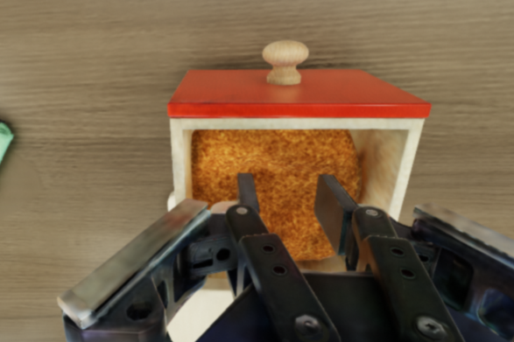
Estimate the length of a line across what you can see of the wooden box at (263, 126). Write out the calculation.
Physical size ≈ 11.2 cm
Edge pixels: (169, 123), (420, 133)
Size in the image = √((420 − 169)² + (133 − 123)²) = 251 px
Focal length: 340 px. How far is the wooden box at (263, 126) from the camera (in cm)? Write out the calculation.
Depth = focal length × physical size ÷ size in the image = 340 × 11.2 ÷ 251 = 15.2 cm
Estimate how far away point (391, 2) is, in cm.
21.4
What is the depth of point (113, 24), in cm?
22.7
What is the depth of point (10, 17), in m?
0.23
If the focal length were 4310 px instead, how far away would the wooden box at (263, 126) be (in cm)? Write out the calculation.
Depth = focal length × physical size ÷ size in the image = 4310 × 11.2 ÷ 251 = 192.3 cm
